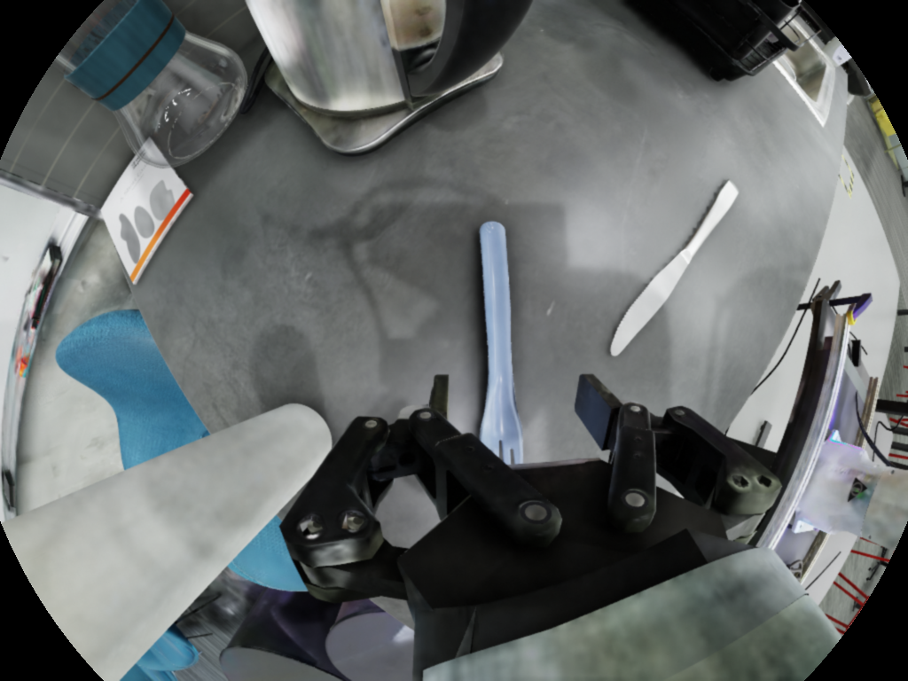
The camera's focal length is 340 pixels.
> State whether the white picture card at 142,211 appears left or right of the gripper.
It's left for the white picture card at 142,211.
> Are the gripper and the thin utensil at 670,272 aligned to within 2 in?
Nope
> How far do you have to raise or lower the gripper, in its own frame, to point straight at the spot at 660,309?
It's 2.9 cm up in the gripper's frame.
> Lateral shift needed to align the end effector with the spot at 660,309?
I'd say 12.4 cm right.
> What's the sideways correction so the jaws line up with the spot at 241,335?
It's 18.5 cm left.
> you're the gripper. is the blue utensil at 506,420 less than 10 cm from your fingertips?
Yep
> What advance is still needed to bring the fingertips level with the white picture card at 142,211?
8.8 cm more.
